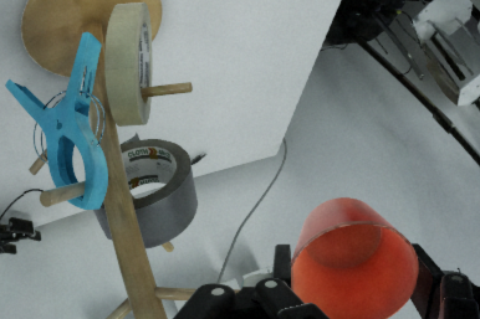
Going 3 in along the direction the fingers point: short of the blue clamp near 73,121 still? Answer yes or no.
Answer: No.
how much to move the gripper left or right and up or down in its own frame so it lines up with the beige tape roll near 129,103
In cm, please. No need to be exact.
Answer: left by 15, up by 8
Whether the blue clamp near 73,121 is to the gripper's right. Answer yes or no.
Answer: No.
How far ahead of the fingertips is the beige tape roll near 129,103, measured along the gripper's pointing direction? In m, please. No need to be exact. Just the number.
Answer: 0.11
